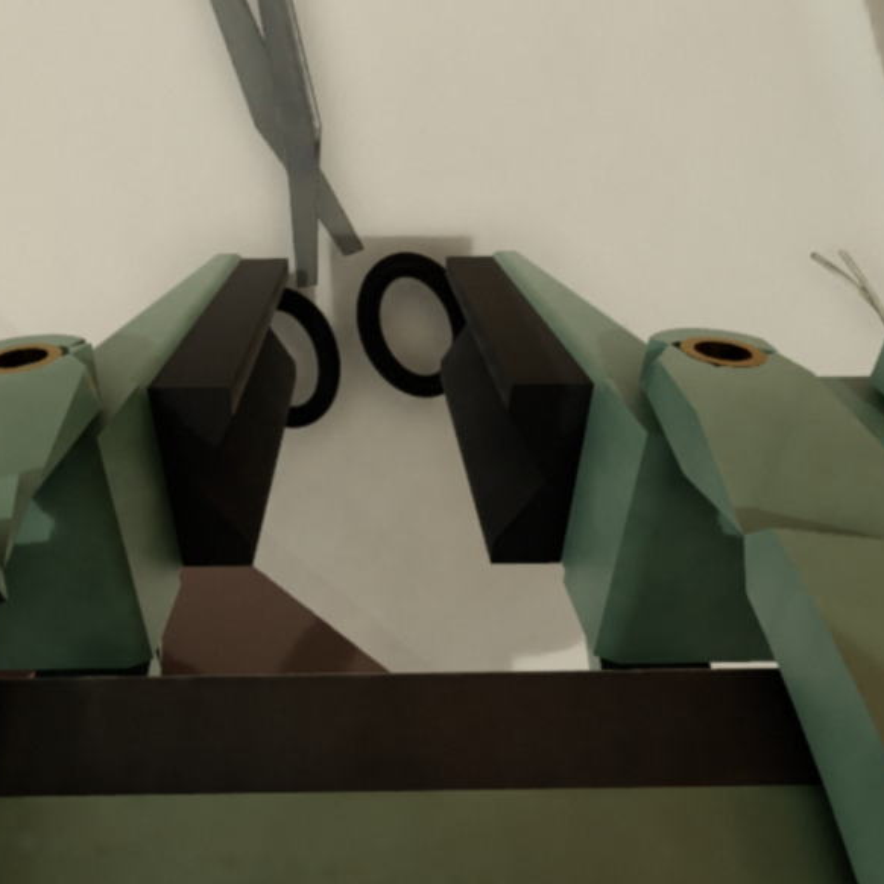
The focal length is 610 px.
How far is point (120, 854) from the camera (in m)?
0.020
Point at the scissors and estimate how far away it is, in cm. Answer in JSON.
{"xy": [296, 114], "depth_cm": 10.7}
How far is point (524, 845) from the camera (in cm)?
2.0
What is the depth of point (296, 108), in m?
0.107
